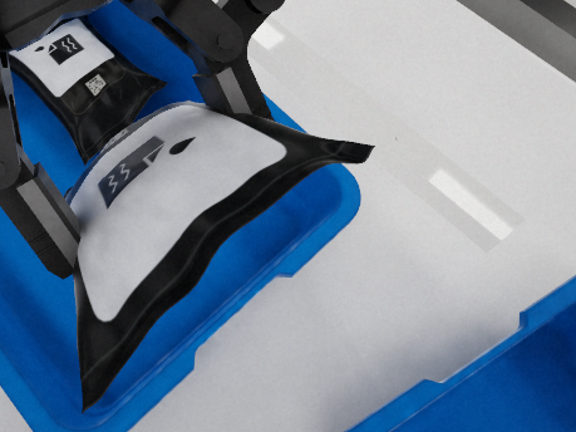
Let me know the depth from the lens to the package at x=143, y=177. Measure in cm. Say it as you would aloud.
thirteen centimetres

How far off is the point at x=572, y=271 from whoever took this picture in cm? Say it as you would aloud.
forty-four centimetres

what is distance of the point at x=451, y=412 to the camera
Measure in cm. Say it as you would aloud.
thirty-seven centimetres

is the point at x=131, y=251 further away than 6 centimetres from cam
yes

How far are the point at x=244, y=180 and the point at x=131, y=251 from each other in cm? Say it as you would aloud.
three centimetres

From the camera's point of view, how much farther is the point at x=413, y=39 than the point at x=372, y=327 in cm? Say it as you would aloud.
thirteen centimetres

